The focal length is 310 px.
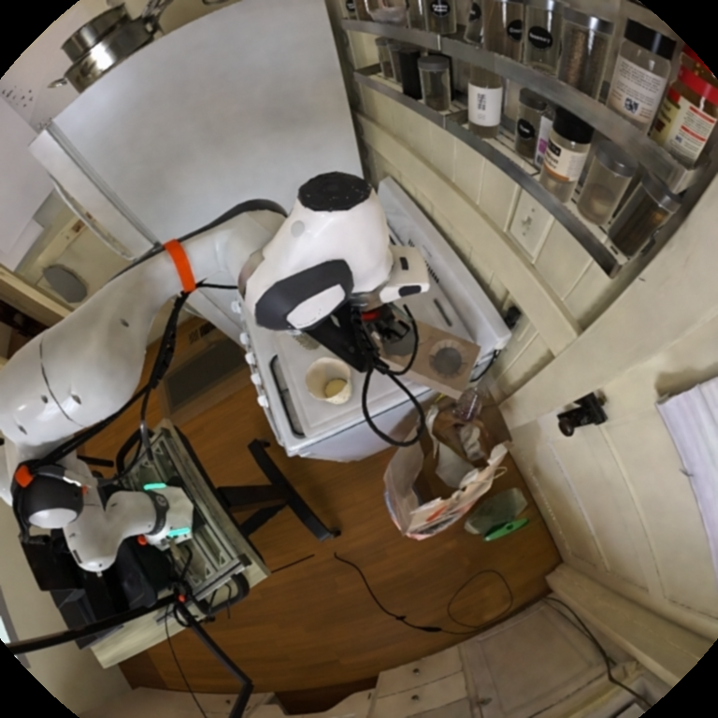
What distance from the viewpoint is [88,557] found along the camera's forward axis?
347 millimetres

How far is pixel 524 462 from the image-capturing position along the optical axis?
4.179 feet

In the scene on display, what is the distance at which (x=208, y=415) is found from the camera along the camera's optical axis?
71.85 inches

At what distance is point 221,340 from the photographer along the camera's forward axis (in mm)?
1982

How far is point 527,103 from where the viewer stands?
0.747 ft

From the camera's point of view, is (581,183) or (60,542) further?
(60,542)

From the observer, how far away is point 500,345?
66.6cm

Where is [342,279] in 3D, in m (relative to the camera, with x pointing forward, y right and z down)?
(0.298, -0.016, -0.078)

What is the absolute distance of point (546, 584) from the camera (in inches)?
45.04

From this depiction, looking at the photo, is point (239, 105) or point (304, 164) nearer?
point (239, 105)

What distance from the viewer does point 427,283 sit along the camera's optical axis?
15.17 inches

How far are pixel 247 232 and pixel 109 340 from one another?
179 millimetres

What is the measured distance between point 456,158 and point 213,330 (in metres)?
1.955

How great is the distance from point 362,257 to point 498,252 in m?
0.367

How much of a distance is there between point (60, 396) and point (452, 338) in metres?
0.637

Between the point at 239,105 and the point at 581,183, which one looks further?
the point at 239,105

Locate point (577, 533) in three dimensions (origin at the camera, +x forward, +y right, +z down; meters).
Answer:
(0.944, 0.912, 0.729)
